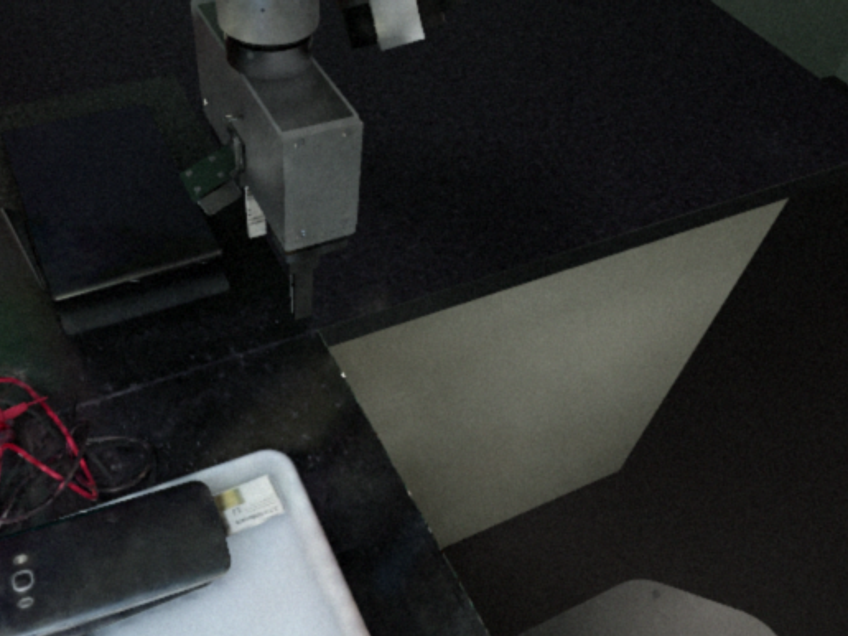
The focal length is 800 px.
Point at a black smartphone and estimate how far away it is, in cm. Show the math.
Location: (55, 562)
Edges: (87, 510), (119, 611)
Size in pixels = √((119 − 87)² + (611 − 510)²) = 106 px
Real size ≈ 7.5 cm
Depth = focal length × real size ÷ size in pixels = 800 × 7.5 ÷ 106 = 56.6 cm
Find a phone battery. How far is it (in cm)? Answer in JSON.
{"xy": [241, 501], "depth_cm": 59.6}
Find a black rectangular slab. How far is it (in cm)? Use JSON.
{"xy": [135, 226], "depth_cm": 76.2}
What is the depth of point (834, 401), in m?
1.857
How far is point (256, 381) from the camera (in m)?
0.678
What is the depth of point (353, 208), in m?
0.432
